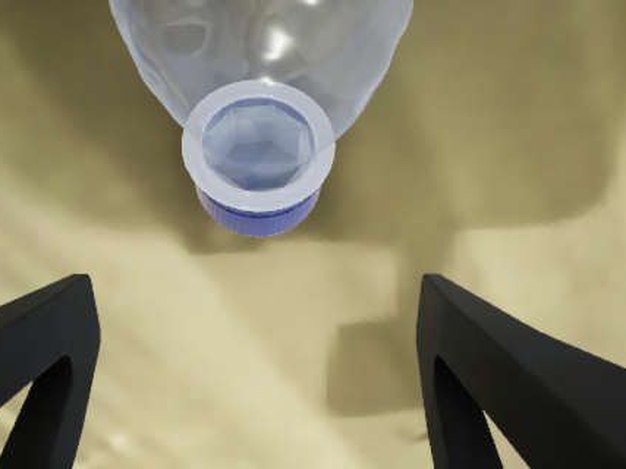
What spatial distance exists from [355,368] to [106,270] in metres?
0.091

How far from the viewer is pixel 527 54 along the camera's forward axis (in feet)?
0.532

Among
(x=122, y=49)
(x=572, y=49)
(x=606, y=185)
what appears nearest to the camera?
(x=122, y=49)

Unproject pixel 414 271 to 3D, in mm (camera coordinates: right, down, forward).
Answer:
(31, 11, 200)

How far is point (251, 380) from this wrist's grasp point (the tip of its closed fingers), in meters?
0.108

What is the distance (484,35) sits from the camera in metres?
0.157

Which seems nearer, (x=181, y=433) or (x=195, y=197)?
(x=195, y=197)

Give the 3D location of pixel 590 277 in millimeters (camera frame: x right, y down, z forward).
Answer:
(90, 14, 215)

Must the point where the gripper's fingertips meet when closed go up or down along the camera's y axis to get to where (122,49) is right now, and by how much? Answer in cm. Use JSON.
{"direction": "up", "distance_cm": 5.3}

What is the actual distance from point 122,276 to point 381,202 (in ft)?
0.245

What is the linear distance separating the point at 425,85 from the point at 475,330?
3.72 inches

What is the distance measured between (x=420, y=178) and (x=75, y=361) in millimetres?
107

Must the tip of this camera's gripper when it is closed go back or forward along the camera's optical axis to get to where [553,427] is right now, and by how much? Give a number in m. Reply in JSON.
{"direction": "back", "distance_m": 0.054}

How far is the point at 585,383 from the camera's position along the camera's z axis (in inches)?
2.48

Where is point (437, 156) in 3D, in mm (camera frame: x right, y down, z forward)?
(33, -21, 175)

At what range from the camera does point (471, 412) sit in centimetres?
9.9

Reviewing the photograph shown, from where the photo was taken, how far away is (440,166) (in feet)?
0.583

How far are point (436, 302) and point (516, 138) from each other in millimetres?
92

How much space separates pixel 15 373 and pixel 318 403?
159mm

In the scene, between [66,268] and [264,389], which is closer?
[66,268]

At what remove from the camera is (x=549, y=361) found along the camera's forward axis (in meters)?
0.069

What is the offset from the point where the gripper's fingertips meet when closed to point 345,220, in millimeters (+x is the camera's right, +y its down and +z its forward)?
(19, -16, 68)

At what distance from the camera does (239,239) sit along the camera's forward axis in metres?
0.180

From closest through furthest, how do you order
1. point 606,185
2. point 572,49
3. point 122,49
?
point 122,49 → point 572,49 → point 606,185

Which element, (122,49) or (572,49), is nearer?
(122,49)

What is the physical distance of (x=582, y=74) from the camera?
16.8 cm

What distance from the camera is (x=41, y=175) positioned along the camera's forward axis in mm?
158
